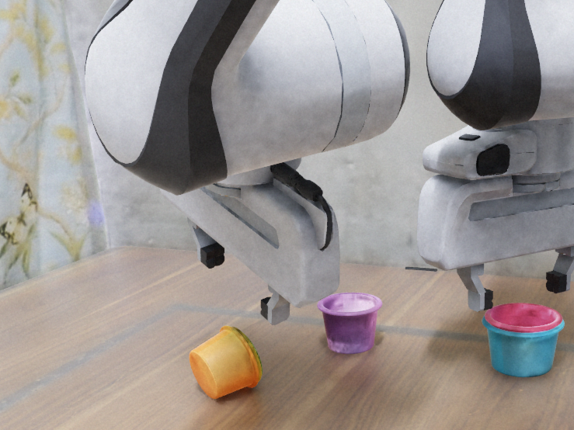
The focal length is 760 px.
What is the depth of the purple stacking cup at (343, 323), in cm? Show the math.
Real size ≈ 5.2 cm
Endpoints: (323, 323), (376, 323)
Size in the image = 376 - 323 = 53 px
Distance from the camera = focal length · real size / size in the image = 760 · 5.2 / 53 = 74.6 cm
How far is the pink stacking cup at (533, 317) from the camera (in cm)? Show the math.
Real size ≈ 7.0 cm
Endpoints: (484, 317), (562, 317)
Size in the image = 562 - 484 = 78 px
Distance from the camera = focal length · real size / size in the image = 760 · 7.0 / 78 = 68.2 cm
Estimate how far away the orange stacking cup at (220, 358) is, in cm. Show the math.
Real size ≈ 5.0 cm
Endpoints: (210, 338), (236, 390)
Size in the image = √((236 - 210)² + (390 - 338)²) = 58 px
Distance from the camera = focal length · real size / size in the image = 760 · 5.0 / 58 = 65.5 cm
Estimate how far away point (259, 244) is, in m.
0.541
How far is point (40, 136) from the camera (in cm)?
104.9
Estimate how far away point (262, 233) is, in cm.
53.8
